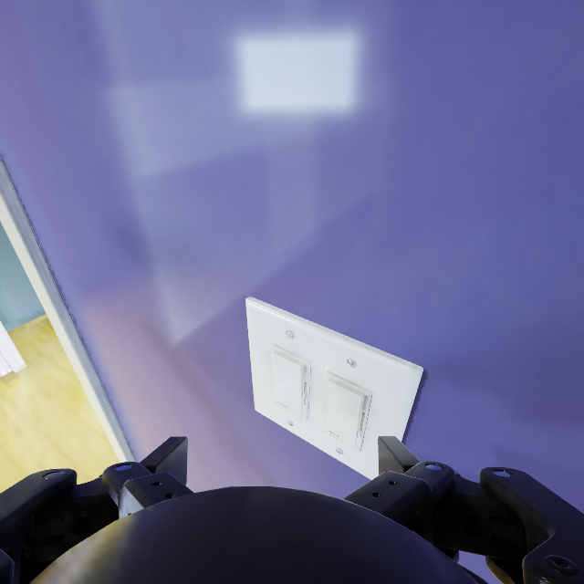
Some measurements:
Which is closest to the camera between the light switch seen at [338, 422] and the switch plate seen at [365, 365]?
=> The switch plate.
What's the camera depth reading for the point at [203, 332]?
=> 12.4 inches.
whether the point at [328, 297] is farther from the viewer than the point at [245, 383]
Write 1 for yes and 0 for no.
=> 0
